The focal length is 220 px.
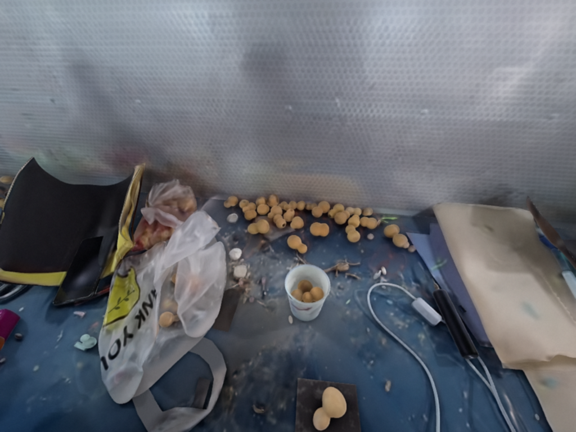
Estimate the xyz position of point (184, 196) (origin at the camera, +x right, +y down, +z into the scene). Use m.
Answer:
(-0.259, -0.050, 0.556)

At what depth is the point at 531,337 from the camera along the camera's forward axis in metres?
0.320

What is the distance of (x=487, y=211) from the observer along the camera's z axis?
532 millimetres

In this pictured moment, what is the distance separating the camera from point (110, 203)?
0.566 meters

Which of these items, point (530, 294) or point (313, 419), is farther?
point (530, 294)

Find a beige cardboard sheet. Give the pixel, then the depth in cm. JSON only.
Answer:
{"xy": [506, 241], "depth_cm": 48.2}

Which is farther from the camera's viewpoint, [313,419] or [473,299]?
[473,299]

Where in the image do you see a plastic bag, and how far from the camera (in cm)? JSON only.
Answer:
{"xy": [126, 360], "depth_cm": 31.8}

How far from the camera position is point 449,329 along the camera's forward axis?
0.353 meters

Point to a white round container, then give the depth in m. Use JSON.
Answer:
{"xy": [297, 275], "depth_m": 0.383}

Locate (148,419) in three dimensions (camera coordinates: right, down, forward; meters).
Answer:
(-0.179, 0.261, 0.284)

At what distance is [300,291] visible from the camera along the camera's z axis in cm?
37.1

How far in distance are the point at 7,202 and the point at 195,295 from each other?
0.397 metres

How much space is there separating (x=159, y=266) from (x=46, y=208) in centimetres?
37.5

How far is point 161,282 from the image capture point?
1.091 ft

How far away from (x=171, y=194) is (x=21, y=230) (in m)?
0.277

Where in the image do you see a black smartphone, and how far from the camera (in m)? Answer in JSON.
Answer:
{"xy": [81, 287], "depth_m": 0.417}

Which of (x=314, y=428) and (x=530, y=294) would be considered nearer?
(x=314, y=428)

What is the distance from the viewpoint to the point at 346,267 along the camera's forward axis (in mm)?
456

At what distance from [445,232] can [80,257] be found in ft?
2.581

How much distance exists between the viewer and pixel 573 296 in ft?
1.293
